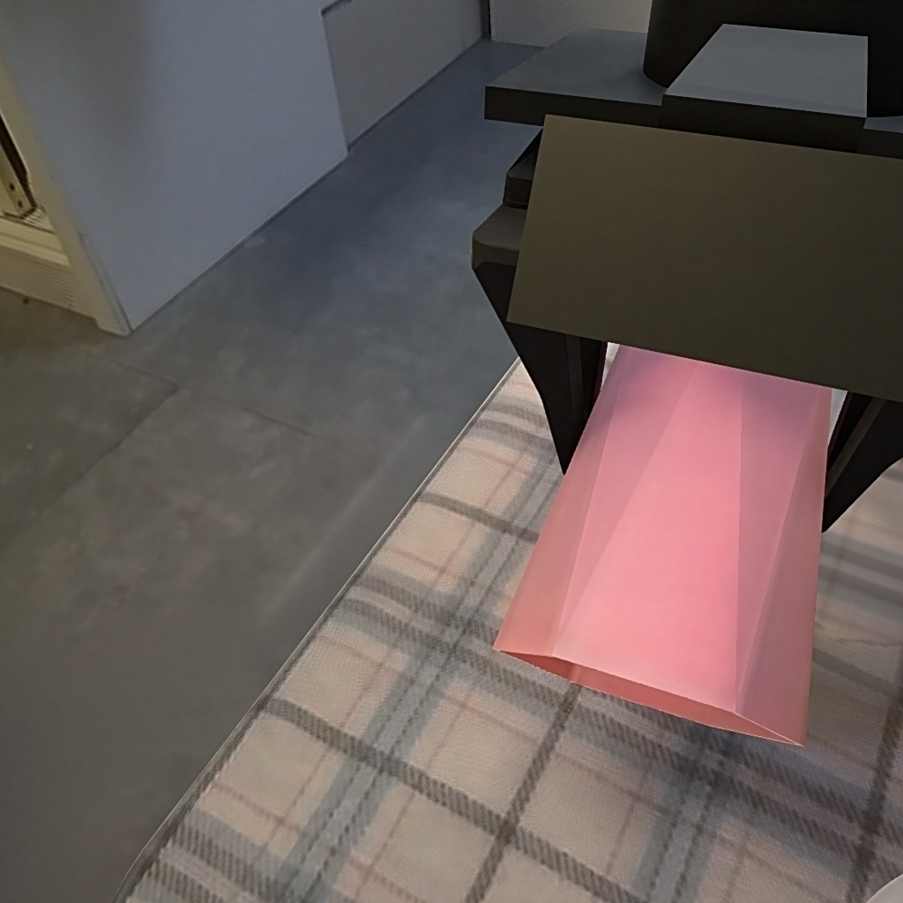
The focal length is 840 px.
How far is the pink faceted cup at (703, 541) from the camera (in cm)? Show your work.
Physical size ≈ 6.2 cm
Edges: (550, 508), (818, 567)
Size in the image = sqrt((818 - 550)^2 + (567 - 508)^2) = 274 px
Distance = focal length * physical size / size in the image = 840 * 6.2 / 274 = 19.0 cm
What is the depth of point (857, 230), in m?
0.081
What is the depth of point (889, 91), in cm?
13.7
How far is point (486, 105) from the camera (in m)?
0.154
